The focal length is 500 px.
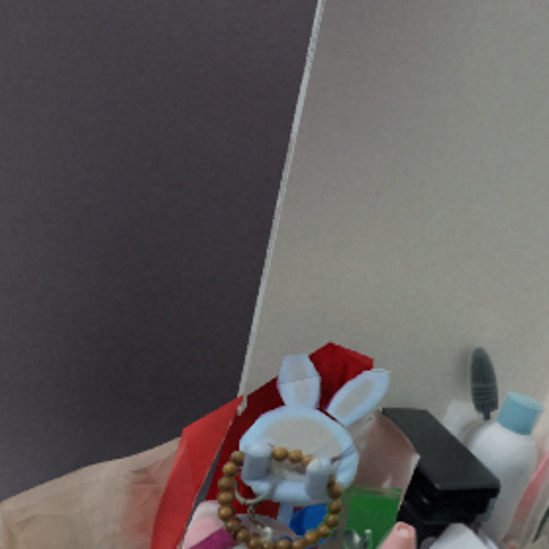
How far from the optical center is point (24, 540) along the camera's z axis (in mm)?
448

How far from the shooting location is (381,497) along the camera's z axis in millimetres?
326

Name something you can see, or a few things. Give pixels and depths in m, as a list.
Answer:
- light blue rabbit holder (299, 422): 0.327 m

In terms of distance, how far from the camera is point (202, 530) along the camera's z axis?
28.7 cm

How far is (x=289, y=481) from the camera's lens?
0.292 metres

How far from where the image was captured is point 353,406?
35.2cm
